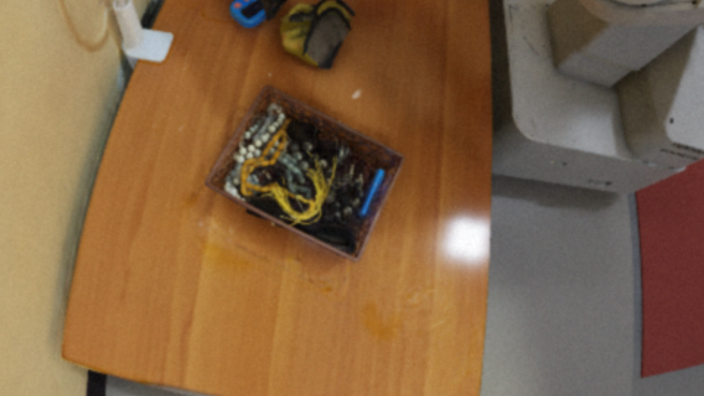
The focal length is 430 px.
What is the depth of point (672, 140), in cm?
70.2
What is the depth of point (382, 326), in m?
0.552
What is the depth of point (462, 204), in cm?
64.6
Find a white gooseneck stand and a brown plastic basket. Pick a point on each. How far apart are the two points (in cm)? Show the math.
White gooseneck stand: at (135, 49), depth ≈ 59.6 cm
Brown plastic basket: at (258, 101), depth ≈ 55.4 cm
Difference across the image ≈ 24.7 cm
Depth difference = 59.6 - 55.4 = 4.2 cm
Distance = sqrt(difference across the image^2 + depth difference^2) = sqrt(24.7^2 + 4.2^2) = 25.1 cm
